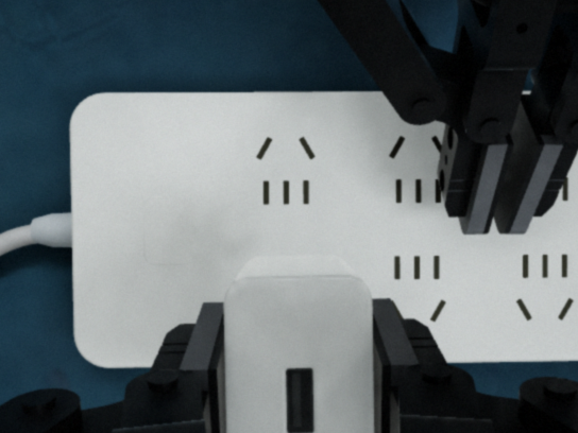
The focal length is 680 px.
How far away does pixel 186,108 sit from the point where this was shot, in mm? 224 mm.
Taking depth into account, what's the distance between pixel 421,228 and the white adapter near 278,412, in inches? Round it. 4 in.
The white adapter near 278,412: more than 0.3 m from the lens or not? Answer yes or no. No.
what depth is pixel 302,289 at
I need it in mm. 130 mm.
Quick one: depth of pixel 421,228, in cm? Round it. 23 cm.
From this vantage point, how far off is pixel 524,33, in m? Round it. 0.15 m.
